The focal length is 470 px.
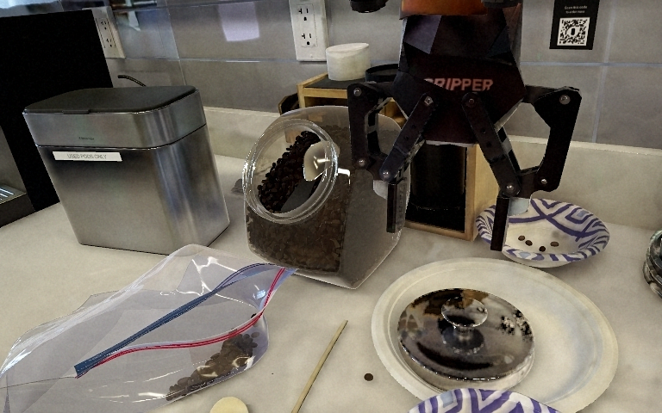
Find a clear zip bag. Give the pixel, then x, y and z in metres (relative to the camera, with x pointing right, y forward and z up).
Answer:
(196, 346), at (-0.126, 0.439, -0.132)

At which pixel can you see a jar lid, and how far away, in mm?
[464,335], 441 mm

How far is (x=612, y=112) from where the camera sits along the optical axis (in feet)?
1.94

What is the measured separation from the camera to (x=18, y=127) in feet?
2.68

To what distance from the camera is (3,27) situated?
30.31 inches

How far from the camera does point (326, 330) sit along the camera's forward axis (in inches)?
19.84

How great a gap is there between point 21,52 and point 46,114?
0.894 feet

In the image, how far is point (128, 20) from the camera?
104.6 cm

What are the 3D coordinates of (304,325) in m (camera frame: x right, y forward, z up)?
(-0.029, 0.515, -0.132)

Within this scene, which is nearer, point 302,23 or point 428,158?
point 428,158

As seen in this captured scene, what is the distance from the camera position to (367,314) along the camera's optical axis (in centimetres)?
52.0

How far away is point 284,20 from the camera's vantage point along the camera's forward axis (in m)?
0.81

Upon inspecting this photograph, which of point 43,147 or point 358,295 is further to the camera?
point 43,147

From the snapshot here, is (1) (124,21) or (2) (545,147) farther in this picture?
(1) (124,21)

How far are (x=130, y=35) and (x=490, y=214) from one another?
89.8 cm

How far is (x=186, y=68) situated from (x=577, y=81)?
0.76m

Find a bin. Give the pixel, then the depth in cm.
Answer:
(94, 160), 63.2 cm

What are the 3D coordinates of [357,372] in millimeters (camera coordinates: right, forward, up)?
(25, 449, -160)

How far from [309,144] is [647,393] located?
0.44 meters

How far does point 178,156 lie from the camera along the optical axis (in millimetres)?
612
